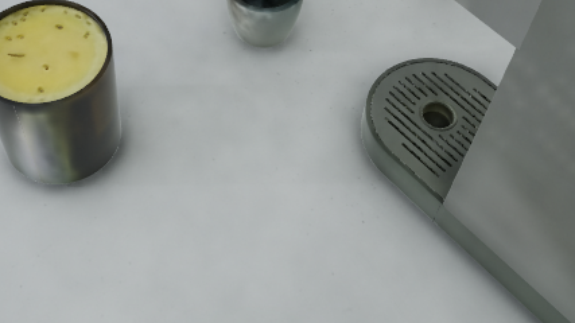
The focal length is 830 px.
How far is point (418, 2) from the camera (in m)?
0.707
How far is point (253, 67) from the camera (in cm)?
65.6
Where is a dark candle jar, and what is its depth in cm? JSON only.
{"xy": [68, 61], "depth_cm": 53.1}
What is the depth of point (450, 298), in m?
0.547
